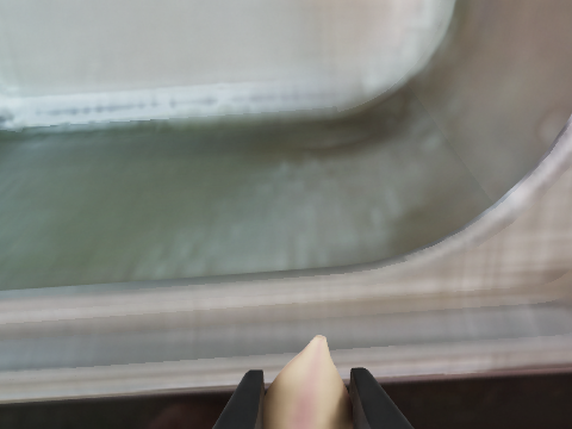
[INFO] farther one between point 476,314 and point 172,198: Point 172,198.
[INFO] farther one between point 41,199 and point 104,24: Point 104,24.
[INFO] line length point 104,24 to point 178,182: 13.1 cm.
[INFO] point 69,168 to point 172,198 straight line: 7.6 cm.
